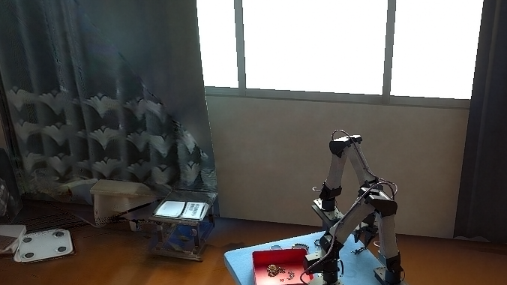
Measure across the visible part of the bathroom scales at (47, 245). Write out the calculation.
Real span ≈ 31.5 cm
Endpoints: (19, 250), (74, 241)
Span in the image = √((74 - 19)² + (250 - 241)²) = 56 px
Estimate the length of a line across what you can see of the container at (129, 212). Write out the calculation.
Real span ≈ 29.7 cm
Endpoints: (128, 230), (132, 182)
Span in the image = √((132 - 128)² + (230 - 182)²) = 48 px
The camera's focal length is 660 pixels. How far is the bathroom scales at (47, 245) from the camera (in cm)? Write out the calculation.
Depth = focal length × real span / span in the image = 660 × 31.5 / 56 = 371.2 cm
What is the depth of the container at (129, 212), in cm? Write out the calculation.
Depth = focal length × real span / span in the image = 660 × 29.7 / 48 = 408.4 cm
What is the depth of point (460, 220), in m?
3.792
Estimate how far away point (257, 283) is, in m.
2.719
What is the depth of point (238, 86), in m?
3.812
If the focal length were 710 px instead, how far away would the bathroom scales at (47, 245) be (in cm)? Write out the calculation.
Depth = focal length × real span / span in the image = 710 × 31.5 / 56 = 399.4 cm
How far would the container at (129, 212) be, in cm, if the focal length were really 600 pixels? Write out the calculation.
Depth = focal length × real span / span in the image = 600 × 29.7 / 48 = 371.2 cm
